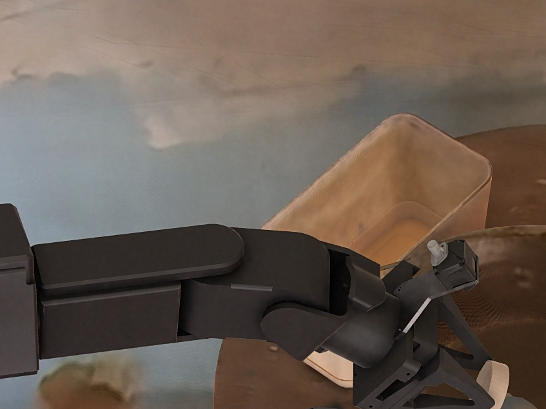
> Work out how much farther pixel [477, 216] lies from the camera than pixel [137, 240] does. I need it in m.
0.41 m
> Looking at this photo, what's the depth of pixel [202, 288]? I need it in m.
2.11 m
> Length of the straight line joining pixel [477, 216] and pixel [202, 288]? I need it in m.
0.48 m
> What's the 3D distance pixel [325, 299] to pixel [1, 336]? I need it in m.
0.23 m
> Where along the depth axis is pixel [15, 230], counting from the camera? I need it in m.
2.09 m
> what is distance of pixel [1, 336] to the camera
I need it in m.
2.08 m
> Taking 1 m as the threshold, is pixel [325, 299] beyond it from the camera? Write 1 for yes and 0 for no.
1
